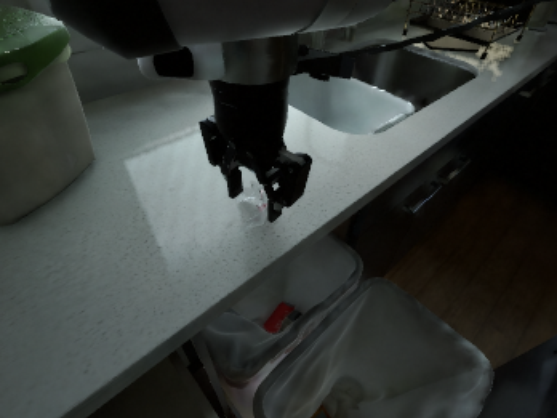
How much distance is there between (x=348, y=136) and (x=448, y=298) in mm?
1137

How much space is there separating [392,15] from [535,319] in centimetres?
150.1

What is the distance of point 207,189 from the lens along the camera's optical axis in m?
0.524

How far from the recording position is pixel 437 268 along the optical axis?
1.513 m

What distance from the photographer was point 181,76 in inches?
9.41

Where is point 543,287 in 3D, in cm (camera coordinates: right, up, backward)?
(129.3, -38.3, -145.2)

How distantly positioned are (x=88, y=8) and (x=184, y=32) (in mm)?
35

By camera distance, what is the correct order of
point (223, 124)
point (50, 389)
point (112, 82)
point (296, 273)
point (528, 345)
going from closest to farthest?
point (223, 124)
point (50, 389)
point (112, 82)
point (296, 273)
point (528, 345)

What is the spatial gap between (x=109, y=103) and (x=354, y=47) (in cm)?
83.9

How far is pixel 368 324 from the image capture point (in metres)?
0.736

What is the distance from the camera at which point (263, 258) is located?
428 mm

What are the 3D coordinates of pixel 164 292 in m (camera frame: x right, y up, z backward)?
(-0.145, -0.106, -0.388)

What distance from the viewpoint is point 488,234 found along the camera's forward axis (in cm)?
168.0

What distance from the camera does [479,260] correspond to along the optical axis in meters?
1.555

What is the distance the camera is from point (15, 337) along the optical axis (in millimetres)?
345

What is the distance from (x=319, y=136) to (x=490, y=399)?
564 millimetres

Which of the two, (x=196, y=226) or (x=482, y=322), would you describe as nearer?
(x=196, y=226)

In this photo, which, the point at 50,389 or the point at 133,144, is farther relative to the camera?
the point at 133,144

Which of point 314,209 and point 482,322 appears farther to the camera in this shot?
point 482,322

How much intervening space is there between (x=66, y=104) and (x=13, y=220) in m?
0.189

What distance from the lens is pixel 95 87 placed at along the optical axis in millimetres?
714

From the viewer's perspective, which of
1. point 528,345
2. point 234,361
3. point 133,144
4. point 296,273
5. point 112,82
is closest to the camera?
point 234,361

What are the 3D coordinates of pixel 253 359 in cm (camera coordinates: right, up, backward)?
(-4.3, -26.7, -53.8)
